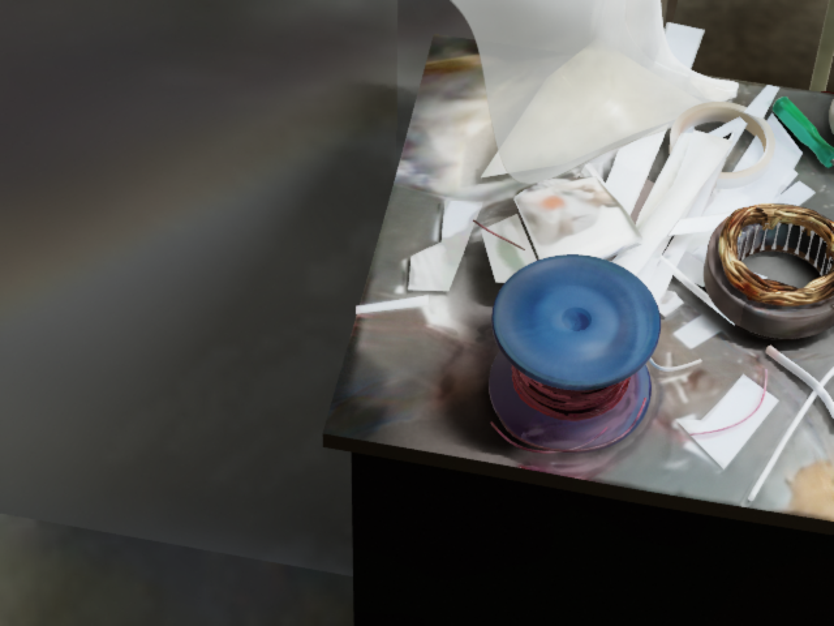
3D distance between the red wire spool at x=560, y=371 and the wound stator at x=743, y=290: 20 cm
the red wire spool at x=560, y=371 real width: 12 cm
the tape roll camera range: 246 cm
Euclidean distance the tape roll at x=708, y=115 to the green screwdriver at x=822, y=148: 11 cm
